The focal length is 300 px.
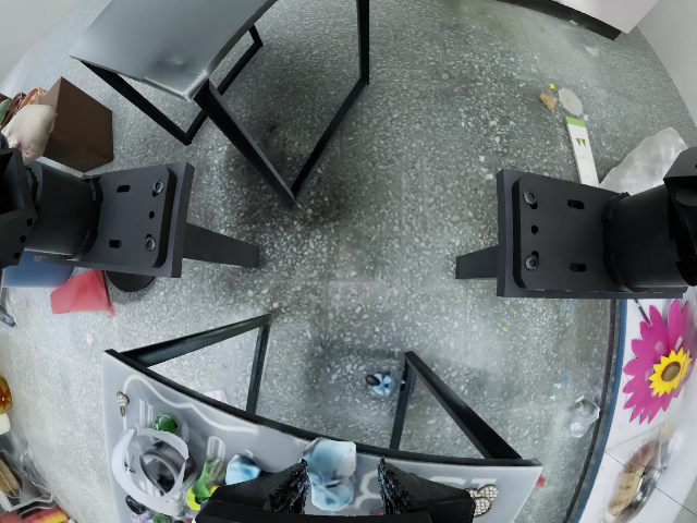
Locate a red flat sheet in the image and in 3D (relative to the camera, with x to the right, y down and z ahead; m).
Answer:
(83, 298), at (-0.713, 0.098, 0.580)

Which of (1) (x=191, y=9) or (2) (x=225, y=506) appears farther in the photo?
(1) (x=191, y=9)

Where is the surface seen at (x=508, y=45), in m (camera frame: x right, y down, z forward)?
(0.425, -0.575, 0.572)

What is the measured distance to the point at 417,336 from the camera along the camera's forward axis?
1.746ft

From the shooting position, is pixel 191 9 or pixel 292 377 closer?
pixel 191 9

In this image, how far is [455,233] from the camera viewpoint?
54.3cm

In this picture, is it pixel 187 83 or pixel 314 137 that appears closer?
pixel 187 83

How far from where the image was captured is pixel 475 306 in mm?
529

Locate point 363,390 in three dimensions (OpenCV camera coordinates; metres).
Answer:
(0.028, 0.243, 0.530)

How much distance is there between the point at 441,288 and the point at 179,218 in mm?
465

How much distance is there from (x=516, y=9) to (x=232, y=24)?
0.920m

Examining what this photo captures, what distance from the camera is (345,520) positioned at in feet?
0.210

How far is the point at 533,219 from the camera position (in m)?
0.152

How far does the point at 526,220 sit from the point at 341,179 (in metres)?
0.451

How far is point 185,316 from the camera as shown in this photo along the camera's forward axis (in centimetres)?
56.5

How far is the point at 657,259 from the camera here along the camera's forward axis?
101mm

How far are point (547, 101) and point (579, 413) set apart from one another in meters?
0.732

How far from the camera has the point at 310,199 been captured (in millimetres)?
567

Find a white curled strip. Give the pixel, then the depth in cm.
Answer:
(167, 463), 14.4 cm
